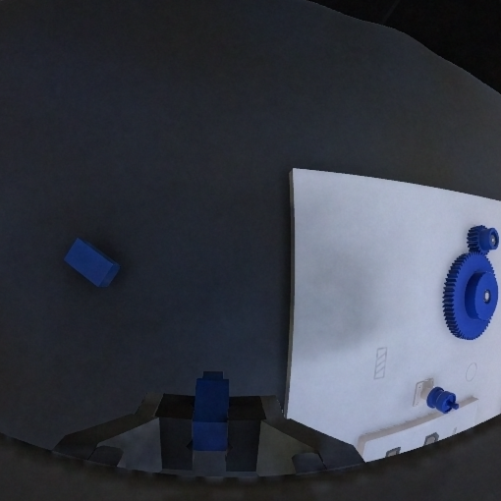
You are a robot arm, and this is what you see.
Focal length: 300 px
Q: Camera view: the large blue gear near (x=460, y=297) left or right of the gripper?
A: right
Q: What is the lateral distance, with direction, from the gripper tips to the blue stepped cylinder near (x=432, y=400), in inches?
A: right: 5.3 inches
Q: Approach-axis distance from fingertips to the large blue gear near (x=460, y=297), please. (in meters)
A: 0.066 meters
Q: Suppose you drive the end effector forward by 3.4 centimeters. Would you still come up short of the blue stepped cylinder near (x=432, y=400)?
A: yes
